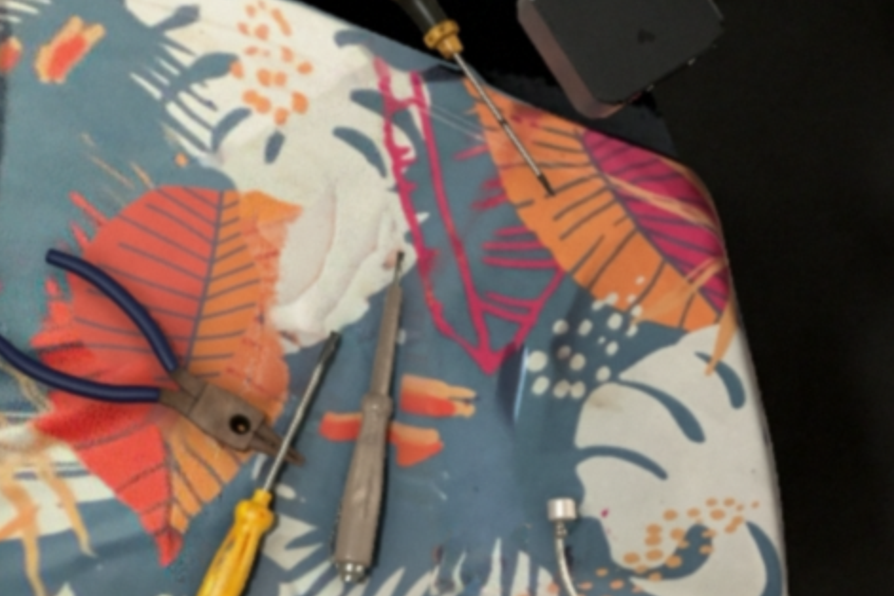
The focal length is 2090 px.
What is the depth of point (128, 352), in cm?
83.6
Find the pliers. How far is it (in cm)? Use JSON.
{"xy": [223, 420], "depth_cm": 81.8}
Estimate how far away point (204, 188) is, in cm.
85.4
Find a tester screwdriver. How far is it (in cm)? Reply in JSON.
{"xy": [369, 471], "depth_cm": 80.4}
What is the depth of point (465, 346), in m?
0.832
